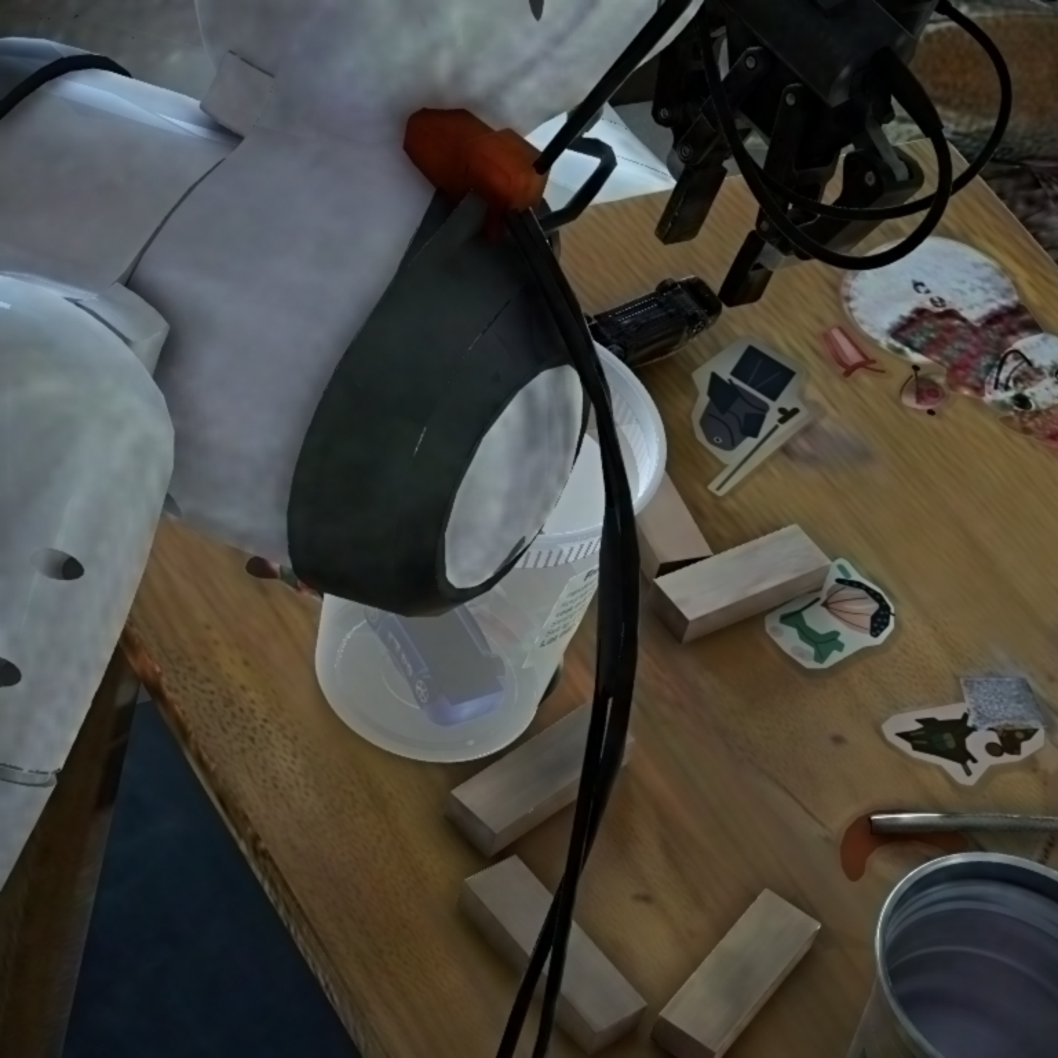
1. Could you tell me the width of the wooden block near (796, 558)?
0.1 feet
